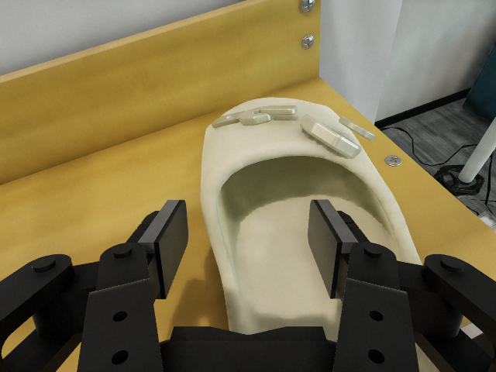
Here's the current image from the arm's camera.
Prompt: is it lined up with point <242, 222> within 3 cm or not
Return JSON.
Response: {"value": true}

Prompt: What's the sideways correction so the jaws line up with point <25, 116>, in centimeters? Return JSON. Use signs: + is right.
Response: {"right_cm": -17.6}

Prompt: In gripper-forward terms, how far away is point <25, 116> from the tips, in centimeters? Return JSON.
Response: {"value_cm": 11.9}

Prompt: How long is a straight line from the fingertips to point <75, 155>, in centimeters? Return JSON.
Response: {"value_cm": 21.4}

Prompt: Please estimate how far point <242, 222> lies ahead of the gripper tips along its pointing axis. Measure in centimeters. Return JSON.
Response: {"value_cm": 2.8}

